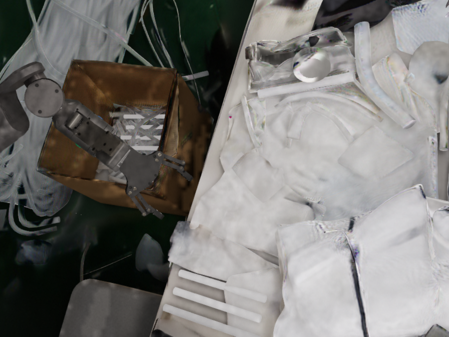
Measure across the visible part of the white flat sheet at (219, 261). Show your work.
Actual size ~ 8.1 cm
Opposite edges: (213, 277), (229, 240)
Apparent size = sqrt((229 - 213)**2 + (277 - 240)**2) = 40 px
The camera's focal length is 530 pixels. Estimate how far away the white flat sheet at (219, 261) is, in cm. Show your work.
Distance = focal length * actual size / apparent size = 530 * 8.1 / 40 = 107.3 cm
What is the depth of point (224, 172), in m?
1.126
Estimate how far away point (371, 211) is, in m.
0.865
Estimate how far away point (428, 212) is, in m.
0.804
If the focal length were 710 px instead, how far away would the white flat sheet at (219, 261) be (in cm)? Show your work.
Distance = focal length * actual size / apparent size = 710 * 8.1 / 40 = 143.8 cm
